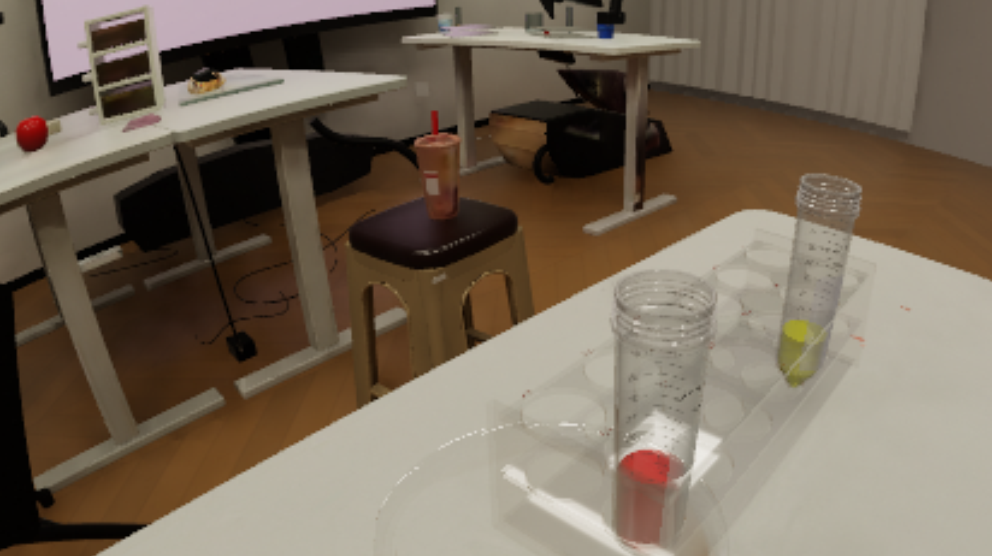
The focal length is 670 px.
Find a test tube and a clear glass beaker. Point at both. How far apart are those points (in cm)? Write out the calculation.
Test tube: pixel (660, 369), depth ≈ 18.6 cm
Clear glass beaker: pixel (535, 528), depth ≈ 18.6 cm
Gap in the image plane ≈ 5.8 cm
Depth gap = 18.6 − 18.6 = 0.0 cm
Total distance = √(gap in the image plane² + depth gap²) = √(5.8² + 0.0²) = 5.8 cm
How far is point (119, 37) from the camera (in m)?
1.265
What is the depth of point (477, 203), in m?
1.377
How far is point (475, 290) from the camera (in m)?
2.000
